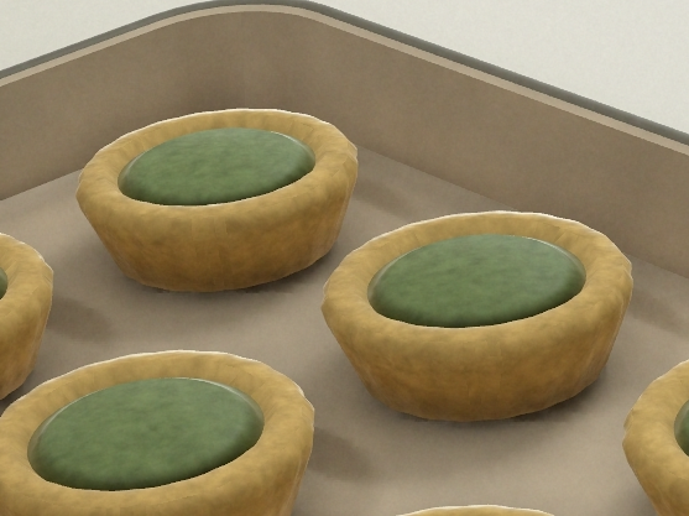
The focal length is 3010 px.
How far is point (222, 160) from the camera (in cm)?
52.4
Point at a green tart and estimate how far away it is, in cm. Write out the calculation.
Location: (166, 206)
Endpoints: (85, 215), (354, 185)
Size in pixels = √((354 − 85)² + (215 − 185)²) = 271 px
True size ≈ 4.6 cm
Depth = focal length × true size / size in pixels = 3010 × 4.6 / 271 = 51.1 cm
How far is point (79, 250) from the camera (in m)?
0.537
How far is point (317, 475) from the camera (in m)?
0.456
